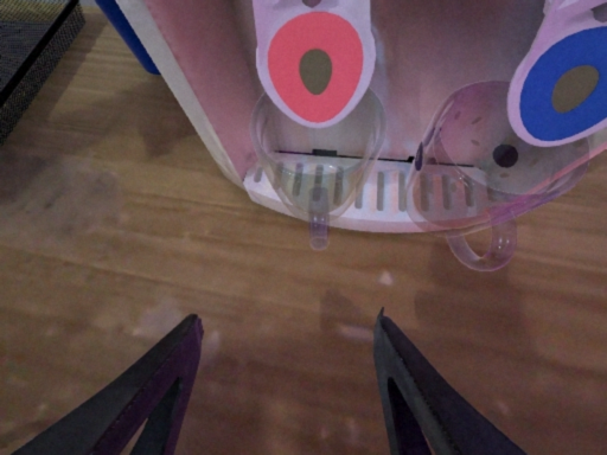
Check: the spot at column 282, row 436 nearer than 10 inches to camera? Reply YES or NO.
YES
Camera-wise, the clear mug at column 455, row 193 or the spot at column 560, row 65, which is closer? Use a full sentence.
Of the clear mug at column 455, row 193 and the spot at column 560, row 65, the camera is closer to the spot at column 560, row 65.
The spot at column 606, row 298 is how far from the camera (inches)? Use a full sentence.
Looking through the camera, the spot at column 606, row 298 is about 8.0 inches away.
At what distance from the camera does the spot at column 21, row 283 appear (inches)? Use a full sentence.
From the viewpoint of this photo, the spot at column 21, row 283 is 9.0 inches away.
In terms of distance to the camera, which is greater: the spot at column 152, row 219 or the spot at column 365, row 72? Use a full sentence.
In this photo, of the spot at column 152, row 219 and the spot at column 365, row 72, the more distant one is the spot at column 152, row 219.
